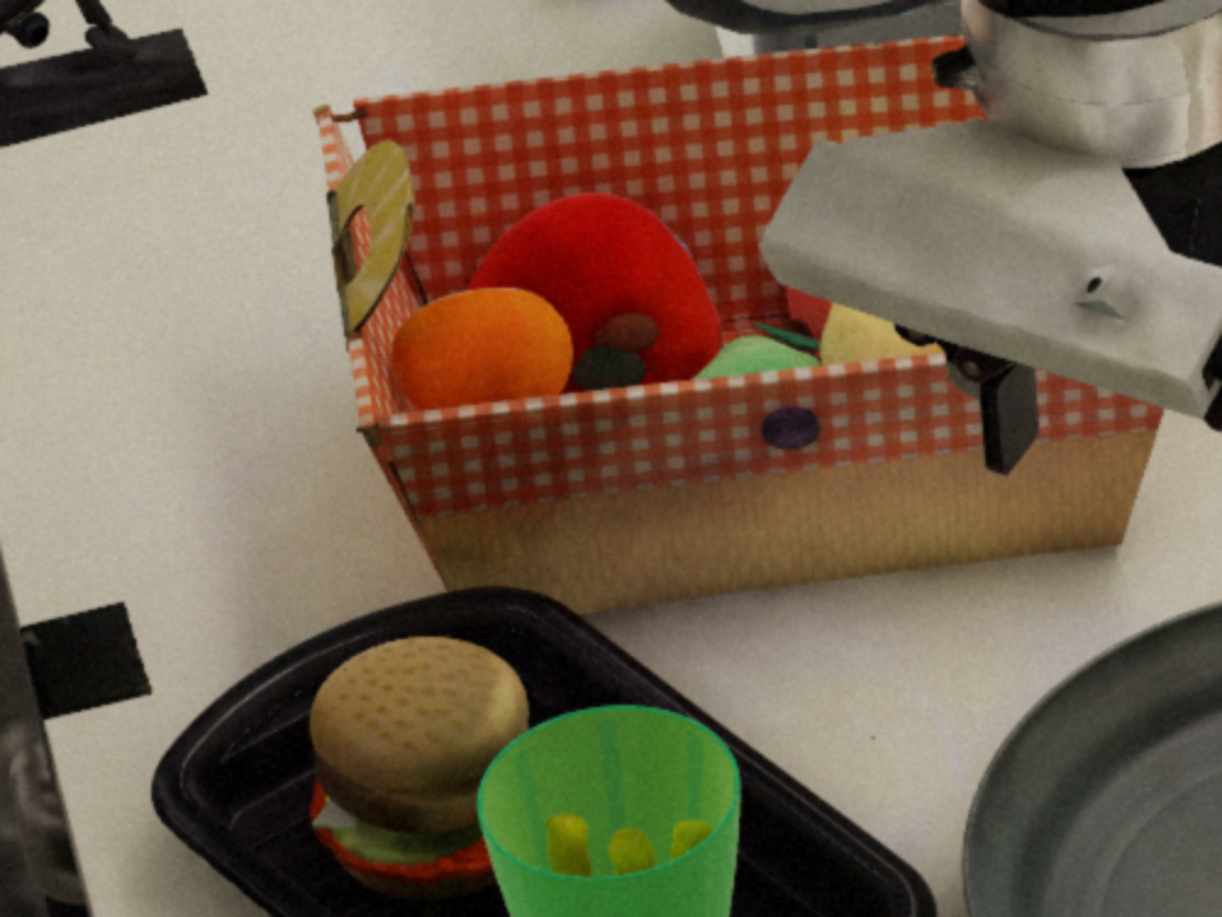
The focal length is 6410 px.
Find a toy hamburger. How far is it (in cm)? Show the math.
Pixel: (428, 730)
Opposite edges: (419, 637), (419, 899)
Apparent size = 899 - 637 = 262 px
Actual size ~ 8.1 cm
Distance = focal length * actual size / apparent size = 6410 * 8.1 / 262 = 198.2 cm
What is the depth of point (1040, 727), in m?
1.977
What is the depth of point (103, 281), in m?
2.247
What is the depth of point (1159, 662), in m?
2.005
